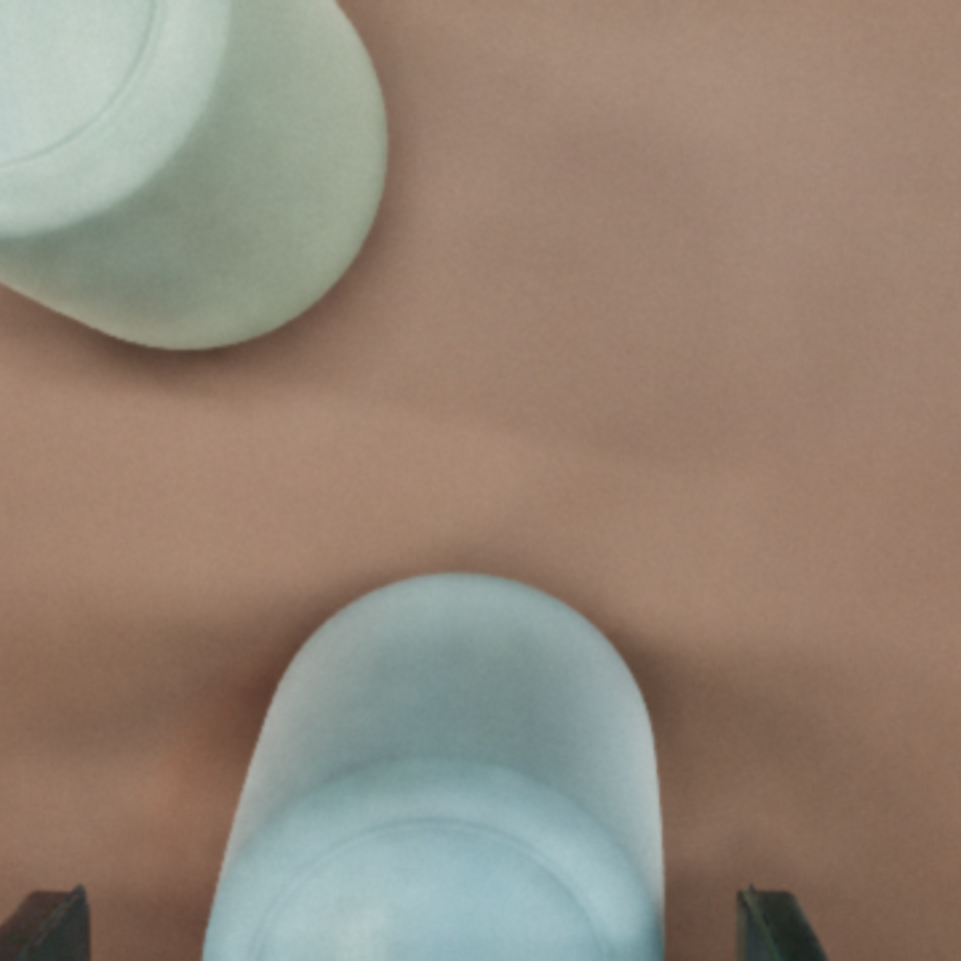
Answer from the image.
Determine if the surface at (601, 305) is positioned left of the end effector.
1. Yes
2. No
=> 2
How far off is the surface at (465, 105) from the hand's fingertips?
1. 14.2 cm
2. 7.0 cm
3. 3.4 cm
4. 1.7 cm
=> 1
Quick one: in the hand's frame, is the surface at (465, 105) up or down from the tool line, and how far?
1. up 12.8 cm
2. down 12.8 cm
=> 1
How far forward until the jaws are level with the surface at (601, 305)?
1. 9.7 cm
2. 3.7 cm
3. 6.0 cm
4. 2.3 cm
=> 3
